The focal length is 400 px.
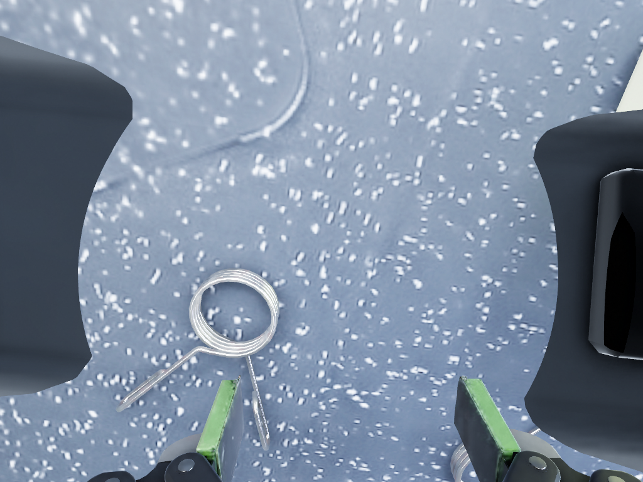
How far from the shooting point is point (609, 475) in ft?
0.36

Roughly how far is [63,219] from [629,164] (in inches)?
0.87

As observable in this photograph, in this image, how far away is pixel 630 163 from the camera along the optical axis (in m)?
0.02

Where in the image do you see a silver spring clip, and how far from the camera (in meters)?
[232, 275], 0.258 meters

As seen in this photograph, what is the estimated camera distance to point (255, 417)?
11.31 inches

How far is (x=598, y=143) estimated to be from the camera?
15mm

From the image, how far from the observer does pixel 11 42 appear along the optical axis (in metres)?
0.01

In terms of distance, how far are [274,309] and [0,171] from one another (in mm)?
248

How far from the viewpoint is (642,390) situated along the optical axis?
0.01 metres

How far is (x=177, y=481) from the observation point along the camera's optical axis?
10.9 cm

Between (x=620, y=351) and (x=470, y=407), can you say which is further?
(x=470, y=407)

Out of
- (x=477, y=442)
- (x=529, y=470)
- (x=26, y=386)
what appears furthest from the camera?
(x=477, y=442)

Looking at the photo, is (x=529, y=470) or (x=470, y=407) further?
(x=470, y=407)

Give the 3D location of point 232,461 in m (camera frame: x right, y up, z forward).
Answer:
(-0.031, -0.076, 0.139)

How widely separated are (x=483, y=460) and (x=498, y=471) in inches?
0.41

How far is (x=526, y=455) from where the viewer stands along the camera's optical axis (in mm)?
116

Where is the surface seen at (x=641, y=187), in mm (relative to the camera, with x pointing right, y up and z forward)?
(11, 2, 14)

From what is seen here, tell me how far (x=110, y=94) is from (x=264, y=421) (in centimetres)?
32.4
